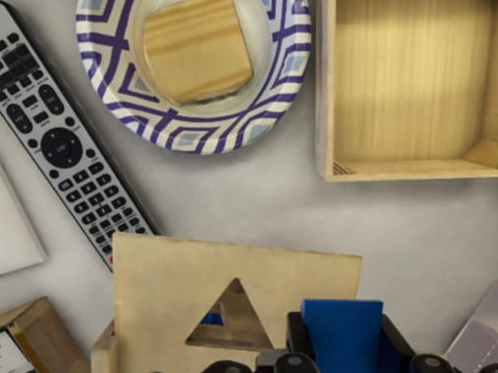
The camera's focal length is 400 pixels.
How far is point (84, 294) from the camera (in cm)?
34.7
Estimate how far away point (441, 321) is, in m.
0.36
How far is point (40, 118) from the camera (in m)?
0.28
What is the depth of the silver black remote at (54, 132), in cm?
29.0
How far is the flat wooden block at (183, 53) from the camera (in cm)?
28.9
